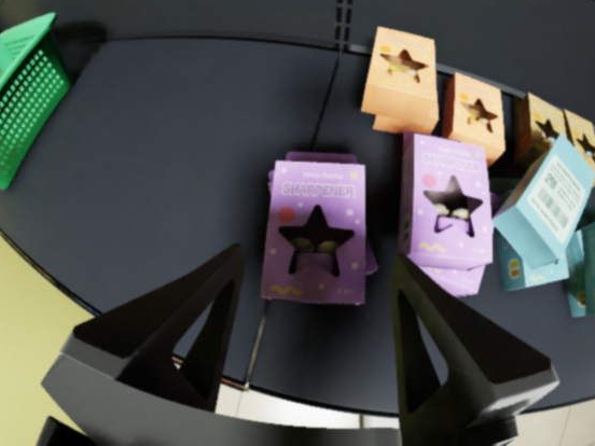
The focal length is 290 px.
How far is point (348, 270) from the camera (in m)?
0.14
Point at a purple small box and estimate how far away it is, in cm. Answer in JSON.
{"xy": [331, 245], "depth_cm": 14.5}
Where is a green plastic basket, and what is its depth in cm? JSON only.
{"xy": [5, 119], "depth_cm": 18.9}
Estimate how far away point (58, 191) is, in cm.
22.3
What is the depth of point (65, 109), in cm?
27.3
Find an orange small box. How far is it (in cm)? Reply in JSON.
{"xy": [401, 67], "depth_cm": 23.8}
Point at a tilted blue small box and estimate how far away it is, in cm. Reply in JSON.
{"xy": [544, 230], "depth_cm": 14.2}
